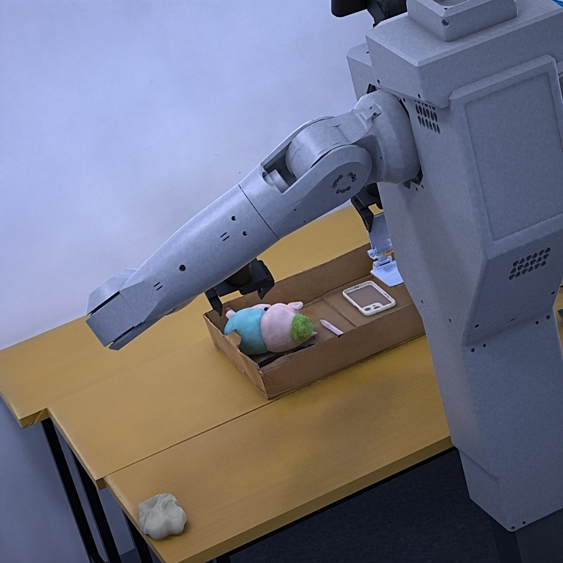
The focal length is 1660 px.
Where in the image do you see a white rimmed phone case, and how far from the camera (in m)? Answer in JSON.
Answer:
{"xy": [371, 291], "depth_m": 3.723}

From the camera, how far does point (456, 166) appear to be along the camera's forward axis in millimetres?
2537

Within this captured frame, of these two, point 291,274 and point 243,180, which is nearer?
point 243,180

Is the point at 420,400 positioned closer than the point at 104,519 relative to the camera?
Yes

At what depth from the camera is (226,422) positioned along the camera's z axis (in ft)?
11.017

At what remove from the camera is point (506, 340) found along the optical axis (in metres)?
2.838

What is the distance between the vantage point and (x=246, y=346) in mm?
3548

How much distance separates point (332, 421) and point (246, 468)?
203 mm

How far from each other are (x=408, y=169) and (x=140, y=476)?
931 millimetres

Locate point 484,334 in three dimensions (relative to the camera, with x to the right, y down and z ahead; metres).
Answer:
(0.343, 0.089, 2.803)

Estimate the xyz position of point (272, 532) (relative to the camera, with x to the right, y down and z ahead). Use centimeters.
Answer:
(-1.7, 46.1, 304.7)

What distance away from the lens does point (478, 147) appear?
2509 millimetres

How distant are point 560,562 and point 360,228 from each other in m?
1.268

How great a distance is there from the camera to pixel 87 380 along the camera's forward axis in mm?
3704

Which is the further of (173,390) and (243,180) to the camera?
(173,390)

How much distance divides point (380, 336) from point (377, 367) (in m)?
0.070

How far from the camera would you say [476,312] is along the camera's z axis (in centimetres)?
271.3

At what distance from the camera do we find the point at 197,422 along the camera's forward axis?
11.107 ft
